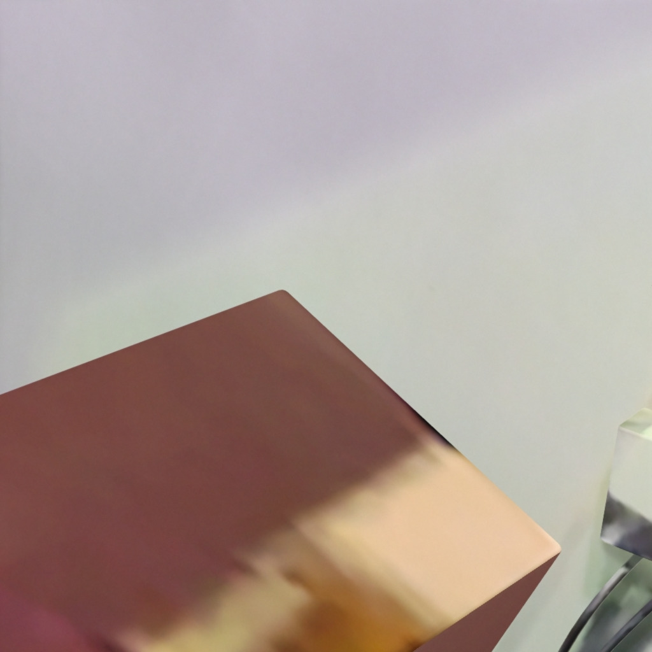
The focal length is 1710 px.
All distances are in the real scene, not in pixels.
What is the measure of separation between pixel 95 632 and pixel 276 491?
0.214 feet

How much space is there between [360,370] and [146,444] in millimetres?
72

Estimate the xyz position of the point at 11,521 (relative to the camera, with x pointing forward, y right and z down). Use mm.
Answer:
(348, -64, 40)

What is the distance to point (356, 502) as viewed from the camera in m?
0.393

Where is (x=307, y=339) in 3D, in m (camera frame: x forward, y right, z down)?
(0.433, -0.005, 0.003)

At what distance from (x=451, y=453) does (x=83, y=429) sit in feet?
0.314

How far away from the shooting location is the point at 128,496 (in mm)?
366

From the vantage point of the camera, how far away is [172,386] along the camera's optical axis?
39.9 cm

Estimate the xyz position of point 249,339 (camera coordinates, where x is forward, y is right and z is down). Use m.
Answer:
(0.423, -0.019, 0.003)

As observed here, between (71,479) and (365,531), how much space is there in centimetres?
6.9

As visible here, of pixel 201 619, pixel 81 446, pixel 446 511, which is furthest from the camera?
pixel 446 511

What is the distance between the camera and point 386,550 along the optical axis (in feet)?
1.263

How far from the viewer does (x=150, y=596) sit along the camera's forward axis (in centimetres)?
34.7

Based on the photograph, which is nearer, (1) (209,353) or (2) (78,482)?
(2) (78,482)

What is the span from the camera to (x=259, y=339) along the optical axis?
16.73 inches

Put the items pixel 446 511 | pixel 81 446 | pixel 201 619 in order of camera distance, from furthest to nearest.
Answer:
pixel 446 511 → pixel 81 446 → pixel 201 619

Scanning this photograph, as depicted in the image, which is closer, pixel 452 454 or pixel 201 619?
pixel 201 619

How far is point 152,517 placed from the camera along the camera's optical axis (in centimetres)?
36.4

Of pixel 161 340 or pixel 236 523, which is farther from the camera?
pixel 161 340

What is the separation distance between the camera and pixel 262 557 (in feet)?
1.207

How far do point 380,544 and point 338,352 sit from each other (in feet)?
0.212

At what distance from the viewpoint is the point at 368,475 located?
402mm

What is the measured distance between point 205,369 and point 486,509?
7.5 cm
